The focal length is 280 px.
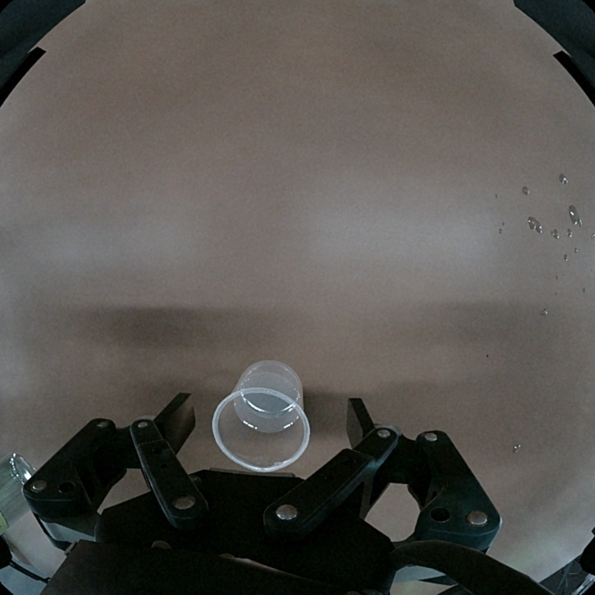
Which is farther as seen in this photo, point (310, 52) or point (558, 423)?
point (558, 423)

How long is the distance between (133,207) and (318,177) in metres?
0.14

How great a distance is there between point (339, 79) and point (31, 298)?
13.08 inches

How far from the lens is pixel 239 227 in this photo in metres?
0.18

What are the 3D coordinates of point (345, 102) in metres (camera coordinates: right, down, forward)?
(0.036, -0.145, 0.175)

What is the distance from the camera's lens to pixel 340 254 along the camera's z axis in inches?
7.20

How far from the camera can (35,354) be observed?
0.618 ft

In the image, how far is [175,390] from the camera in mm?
189

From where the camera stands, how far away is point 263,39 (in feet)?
0.56

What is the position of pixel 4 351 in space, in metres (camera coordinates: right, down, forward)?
(-0.324, 0.059, 0.189)

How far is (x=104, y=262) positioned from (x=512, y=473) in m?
0.43

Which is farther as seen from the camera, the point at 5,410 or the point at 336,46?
the point at 5,410

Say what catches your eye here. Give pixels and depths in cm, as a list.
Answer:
- small clear cup (260, 405): 16.4 cm

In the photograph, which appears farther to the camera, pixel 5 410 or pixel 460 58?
pixel 5 410

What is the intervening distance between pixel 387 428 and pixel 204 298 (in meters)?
0.14

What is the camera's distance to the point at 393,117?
0.18 metres

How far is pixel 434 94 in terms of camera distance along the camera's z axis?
17.4cm

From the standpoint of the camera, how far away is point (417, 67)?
6.77 inches
